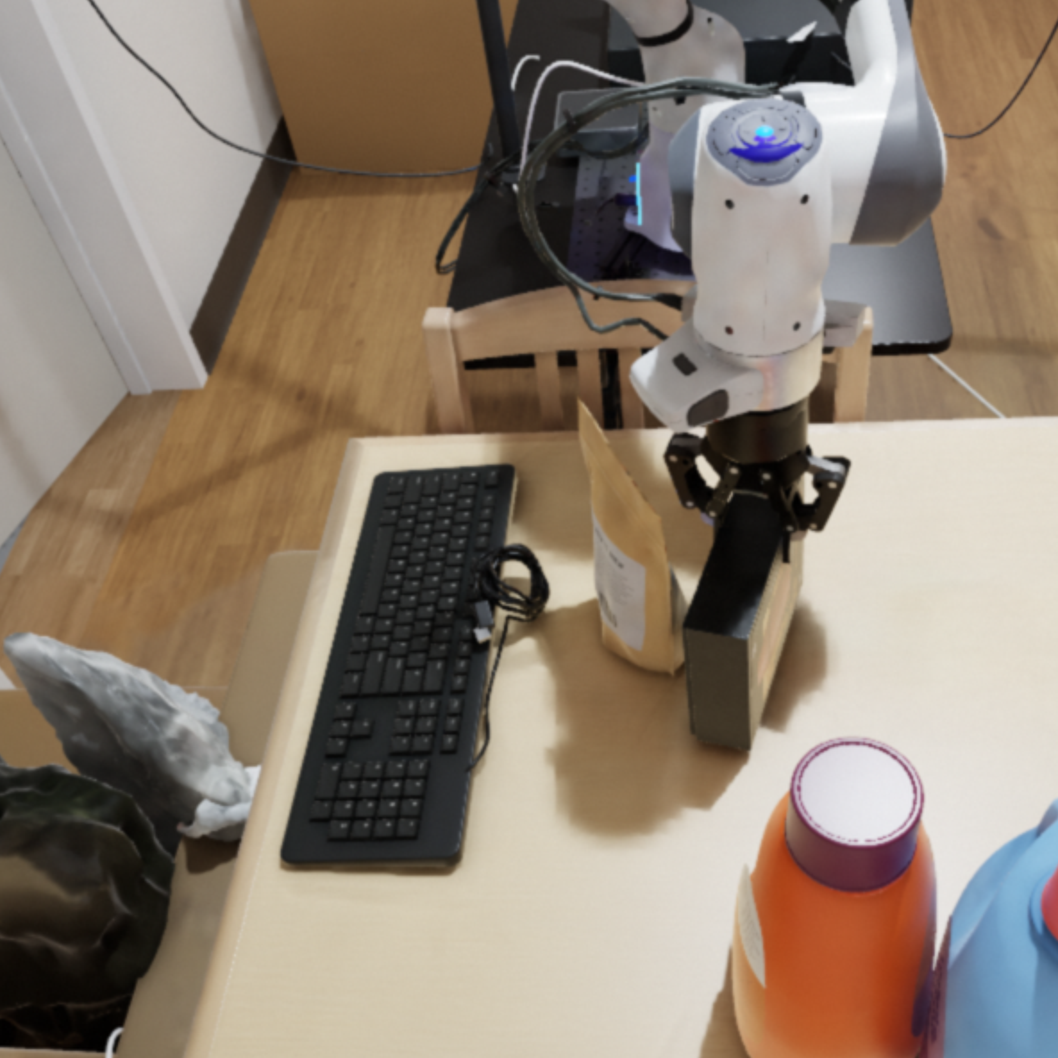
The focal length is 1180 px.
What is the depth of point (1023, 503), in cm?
113.9
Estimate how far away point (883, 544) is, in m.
1.120
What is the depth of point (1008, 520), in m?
1.126
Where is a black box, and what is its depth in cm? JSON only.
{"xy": [717, 671], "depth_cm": 90.8}
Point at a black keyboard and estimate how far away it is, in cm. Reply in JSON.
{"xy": [351, 815], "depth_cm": 95.9}
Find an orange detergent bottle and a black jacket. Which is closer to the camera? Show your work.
Orange detergent bottle: at (833, 1008), depth ≈ 68.6 cm
Black jacket: at (79, 890), depth ≈ 92.6 cm
Comparison: 68.6 < 92.6
Answer: orange detergent bottle
